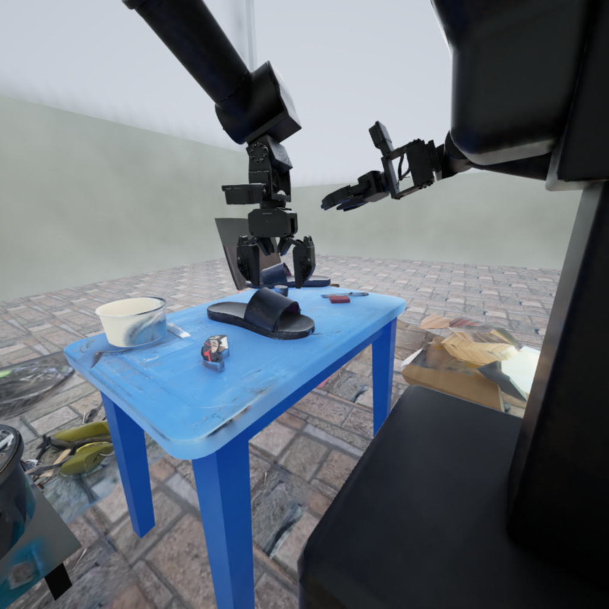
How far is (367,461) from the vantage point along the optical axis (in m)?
0.561

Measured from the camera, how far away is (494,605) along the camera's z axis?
0.350 meters

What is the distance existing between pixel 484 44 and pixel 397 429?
655 mm

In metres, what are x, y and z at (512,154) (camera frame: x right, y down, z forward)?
(0.269, -0.194, 0.363)

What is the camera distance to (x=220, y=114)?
47.0cm

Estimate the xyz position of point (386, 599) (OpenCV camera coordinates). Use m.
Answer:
(0.104, 0.376, 0.357)

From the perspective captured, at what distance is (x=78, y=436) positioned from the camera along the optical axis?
0.959m

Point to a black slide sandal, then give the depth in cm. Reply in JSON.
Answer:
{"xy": [264, 316], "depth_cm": 54.7}

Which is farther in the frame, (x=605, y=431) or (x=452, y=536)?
(x=452, y=536)

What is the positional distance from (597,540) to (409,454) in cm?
26.8

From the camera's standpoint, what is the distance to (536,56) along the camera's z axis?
10.67 inches

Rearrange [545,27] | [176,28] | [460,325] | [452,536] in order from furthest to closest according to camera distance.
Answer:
[460,325] → [452,536] → [176,28] → [545,27]

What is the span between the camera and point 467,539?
0.422 meters

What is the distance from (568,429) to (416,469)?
278 millimetres

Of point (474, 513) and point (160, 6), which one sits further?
point (474, 513)

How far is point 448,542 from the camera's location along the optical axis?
41.9 cm

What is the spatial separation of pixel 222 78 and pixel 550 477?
710 mm

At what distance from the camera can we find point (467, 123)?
0.318 meters
